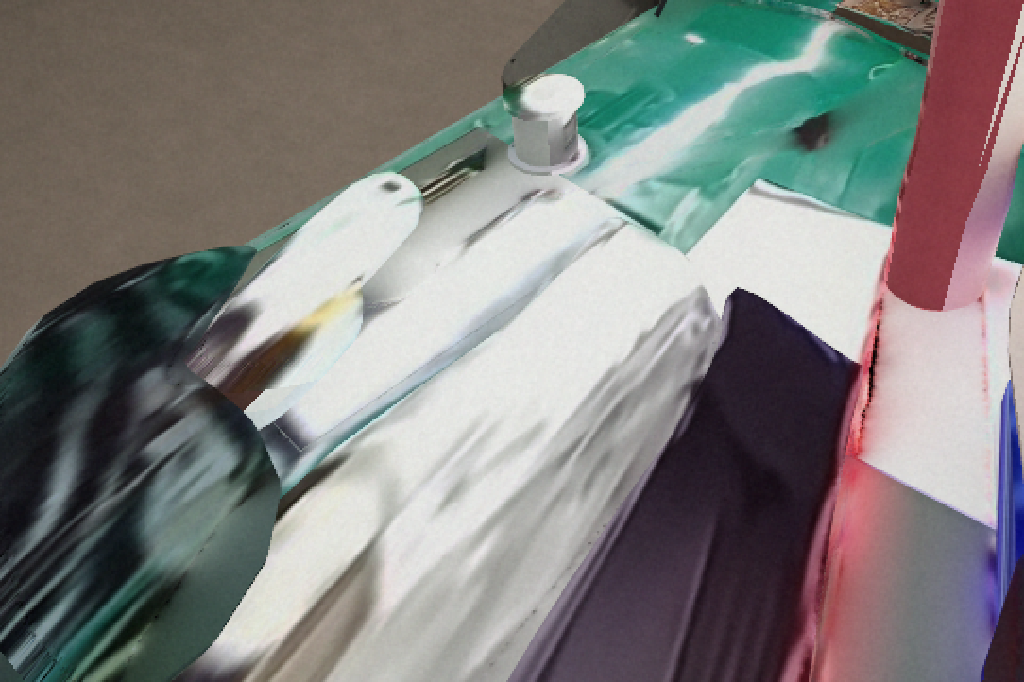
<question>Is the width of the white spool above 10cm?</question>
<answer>No.</answer>
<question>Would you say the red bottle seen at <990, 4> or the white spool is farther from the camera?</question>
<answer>white spool</answer>
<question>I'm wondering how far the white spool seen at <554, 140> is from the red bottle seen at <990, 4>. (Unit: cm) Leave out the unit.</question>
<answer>40.6</answer>
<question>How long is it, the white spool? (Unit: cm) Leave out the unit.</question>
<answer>9.5</answer>
